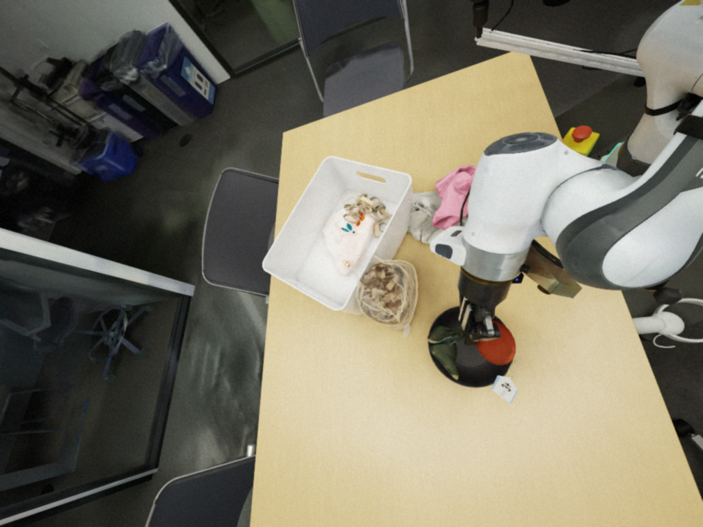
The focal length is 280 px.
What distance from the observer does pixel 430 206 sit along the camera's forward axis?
30.20 inches

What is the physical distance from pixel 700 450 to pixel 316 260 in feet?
5.657

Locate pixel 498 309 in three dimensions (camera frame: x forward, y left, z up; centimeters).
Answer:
(66.2, -35.2, -11.1)

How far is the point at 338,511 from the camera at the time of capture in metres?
0.642

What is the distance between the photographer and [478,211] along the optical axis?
0.347 meters

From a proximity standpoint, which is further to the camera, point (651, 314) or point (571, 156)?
point (651, 314)

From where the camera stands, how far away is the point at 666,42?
448 millimetres

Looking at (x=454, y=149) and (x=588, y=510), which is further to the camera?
(x=454, y=149)

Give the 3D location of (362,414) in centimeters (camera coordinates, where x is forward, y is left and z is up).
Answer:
(69.2, -2.8, -37.8)

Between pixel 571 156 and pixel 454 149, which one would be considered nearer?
pixel 571 156

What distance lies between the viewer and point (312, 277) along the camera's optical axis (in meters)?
0.875

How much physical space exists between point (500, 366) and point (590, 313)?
8.84 inches

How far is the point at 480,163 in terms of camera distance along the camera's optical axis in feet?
1.092

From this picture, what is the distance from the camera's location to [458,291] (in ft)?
2.322

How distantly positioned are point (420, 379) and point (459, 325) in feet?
0.535

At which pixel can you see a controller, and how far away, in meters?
(669,322), 0.588 meters

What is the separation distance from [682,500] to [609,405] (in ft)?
0.507

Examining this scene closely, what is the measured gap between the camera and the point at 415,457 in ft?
2.044
